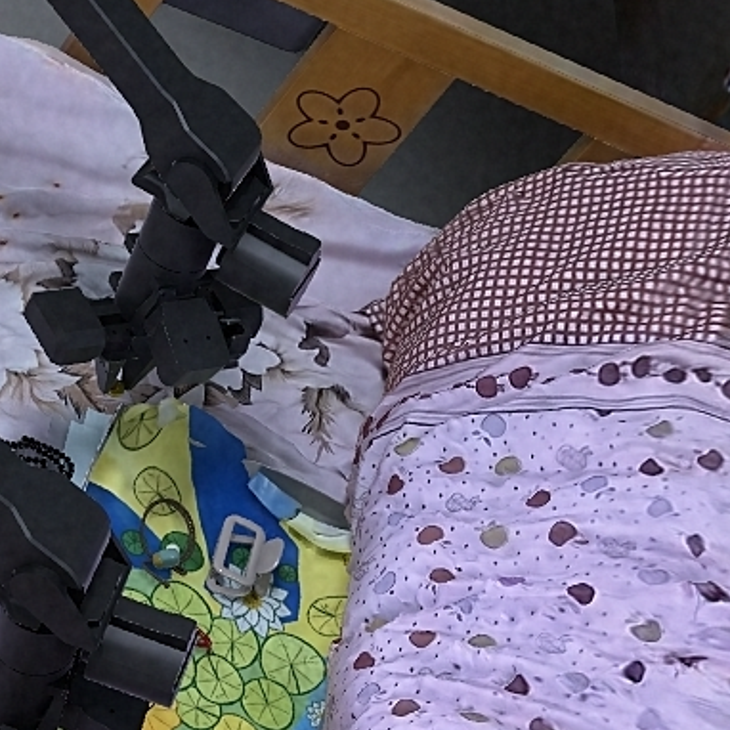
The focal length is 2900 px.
- further back: the point at (281, 142) or the point at (555, 669): the point at (281, 142)
- further back: the point at (207, 67) or the point at (721, 558): the point at (207, 67)
- further back: the brown hair tie at (163, 560) or the point at (10, 486): the brown hair tie at (163, 560)
